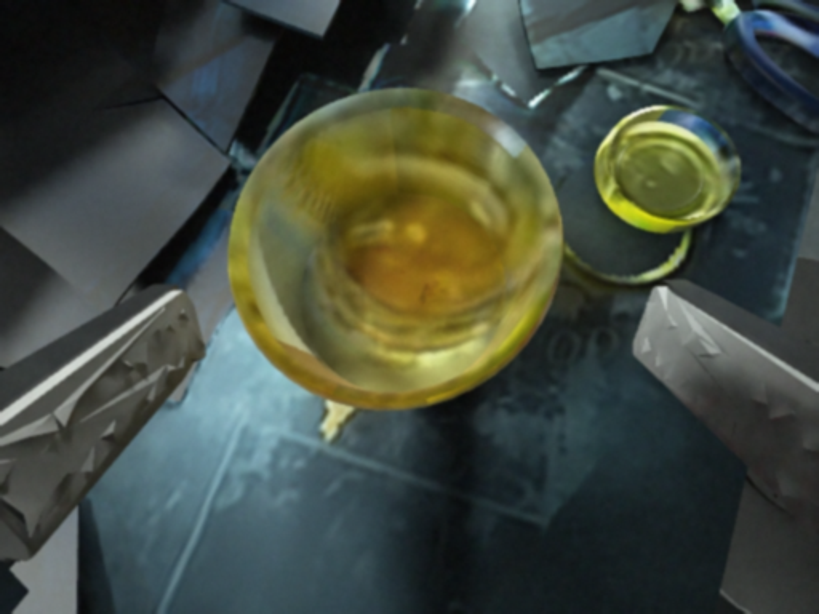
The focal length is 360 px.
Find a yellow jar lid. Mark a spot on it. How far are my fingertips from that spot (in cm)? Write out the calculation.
Where the fingertips would meet: pixel (418, 322), depth ≈ 6.9 cm
Yellow jar lid: pixel (699, 170), depth ≈ 16.5 cm
Forward = object depth - fingertip depth = 16.5 - 6.9 = 9.6 cm
Right of the fingertips ≈ 13.2 cm
Down from the fingertips ≈ -6.6 cm
Distance = √(forward² + right² + down²) = √(9.6² + 13.2² + (-6.6)²) = 17.6 cm
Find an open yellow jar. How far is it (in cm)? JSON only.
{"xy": [395, 258], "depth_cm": 9.8}
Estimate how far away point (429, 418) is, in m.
0.145
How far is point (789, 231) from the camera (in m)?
0.161
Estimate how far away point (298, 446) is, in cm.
14.3
